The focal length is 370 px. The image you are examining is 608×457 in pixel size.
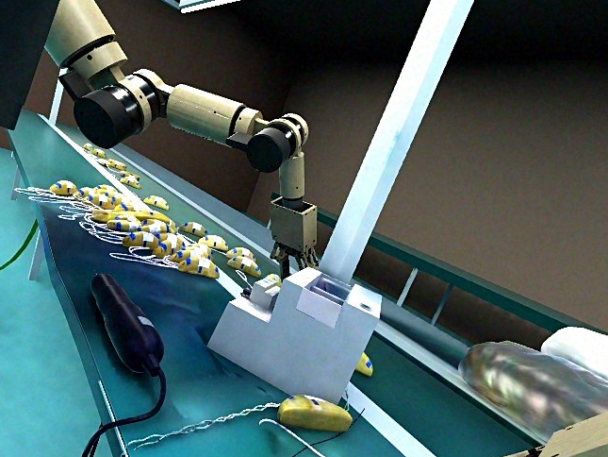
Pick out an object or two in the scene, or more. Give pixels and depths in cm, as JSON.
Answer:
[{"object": "pale post", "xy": [386, 158], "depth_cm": 58.6}, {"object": "white dispenser", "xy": [293, 320], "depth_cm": 47.1}]

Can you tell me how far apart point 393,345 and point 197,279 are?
452 mm

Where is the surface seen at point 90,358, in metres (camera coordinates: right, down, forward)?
(-0.240, 0.145, 0.384)

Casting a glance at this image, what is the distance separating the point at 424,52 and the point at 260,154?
28.1 cm

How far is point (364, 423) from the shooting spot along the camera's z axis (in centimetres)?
47.4

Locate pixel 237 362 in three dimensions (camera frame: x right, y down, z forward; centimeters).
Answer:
(-9.3, 18.2, 48.6)

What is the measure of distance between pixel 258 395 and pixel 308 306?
0.12 m

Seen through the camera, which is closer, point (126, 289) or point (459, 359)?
point (126, 289)

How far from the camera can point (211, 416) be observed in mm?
367

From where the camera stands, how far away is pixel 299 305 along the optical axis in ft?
1.54

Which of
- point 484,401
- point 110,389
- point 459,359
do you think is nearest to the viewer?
point 110,389

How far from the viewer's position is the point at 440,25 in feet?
1.89

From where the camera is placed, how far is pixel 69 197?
93.1cm

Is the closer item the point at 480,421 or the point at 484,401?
the point at 480,421

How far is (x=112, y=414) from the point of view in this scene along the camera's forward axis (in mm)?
318

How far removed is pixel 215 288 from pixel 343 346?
360 millimetres

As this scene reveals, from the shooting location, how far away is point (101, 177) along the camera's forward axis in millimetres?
1398

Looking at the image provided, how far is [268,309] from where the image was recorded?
51.3 centimetres
